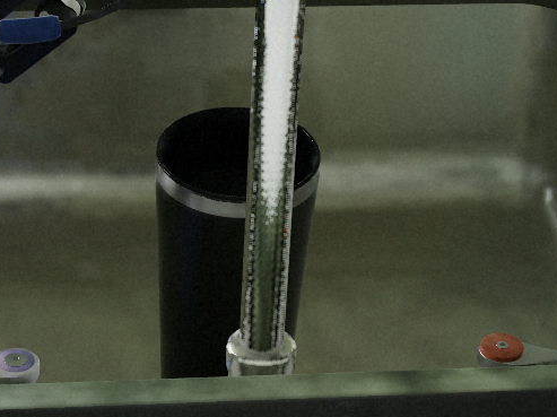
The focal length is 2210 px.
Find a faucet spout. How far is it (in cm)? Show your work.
Position in the image: (287, 41)
Edge pixels: (247, 175), (293, 178)
Apparent size = sqrt((293 - 247)^2 + (178 - 175)^2) = 46 px
True size ≈ 1.8 cm
Depth = focal length * true size / apparent size = 2210 * 1.8 / 46 = 86.5 cm
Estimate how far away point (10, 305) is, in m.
1.304
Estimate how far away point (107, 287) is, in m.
1.322
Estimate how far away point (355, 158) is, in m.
1.400
